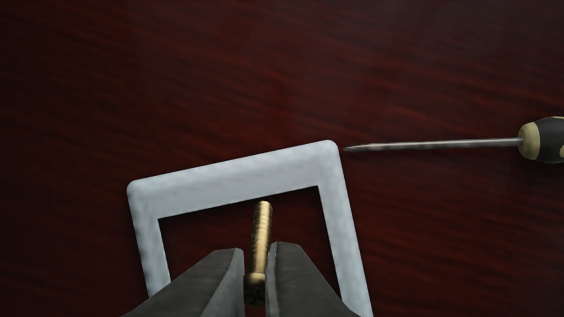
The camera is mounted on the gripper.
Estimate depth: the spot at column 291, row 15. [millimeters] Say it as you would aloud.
Two hundred thirty-eight millimetres
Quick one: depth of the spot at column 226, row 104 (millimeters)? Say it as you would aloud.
Two hundred thirty-eight millimetres
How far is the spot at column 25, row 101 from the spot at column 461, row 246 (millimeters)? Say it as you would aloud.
One hundred eighty-nine millimetres
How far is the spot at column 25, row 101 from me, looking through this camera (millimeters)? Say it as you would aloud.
Two hundred thirty-nine millimetres
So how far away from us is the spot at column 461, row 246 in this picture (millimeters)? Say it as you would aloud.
Two hundred thirty-eight millimetres
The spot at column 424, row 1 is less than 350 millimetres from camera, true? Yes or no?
Yes
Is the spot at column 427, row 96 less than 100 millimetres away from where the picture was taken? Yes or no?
No
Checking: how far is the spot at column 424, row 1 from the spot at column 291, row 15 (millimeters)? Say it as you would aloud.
Fifty-five millimetres
